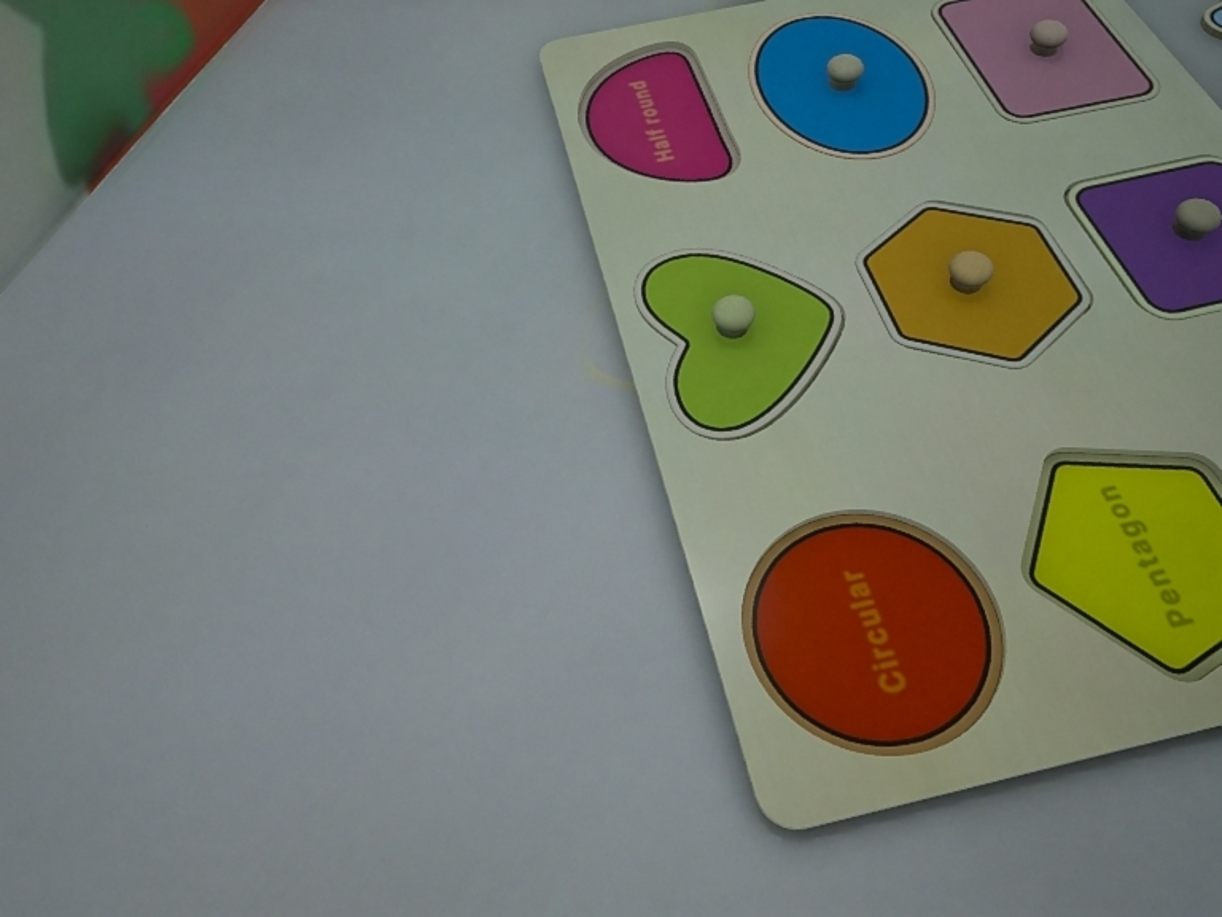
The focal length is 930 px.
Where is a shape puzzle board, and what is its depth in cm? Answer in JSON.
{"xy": [969, 537], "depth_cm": 25.3}
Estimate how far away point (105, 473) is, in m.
0.29
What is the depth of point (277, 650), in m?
0.25
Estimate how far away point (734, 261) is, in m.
0.31
